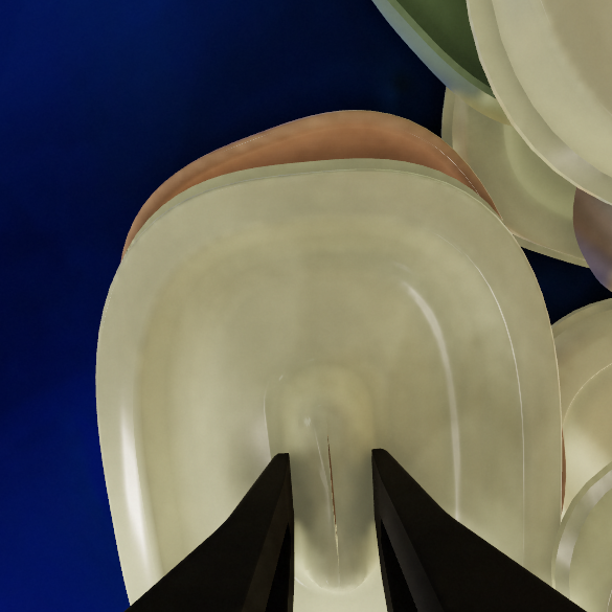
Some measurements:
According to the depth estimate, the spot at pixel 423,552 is 65mm from the camera.
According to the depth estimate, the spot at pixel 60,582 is 205mm from the camera.
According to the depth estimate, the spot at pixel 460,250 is 93mm from the camera.
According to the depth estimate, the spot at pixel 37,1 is 134mm from the camera.
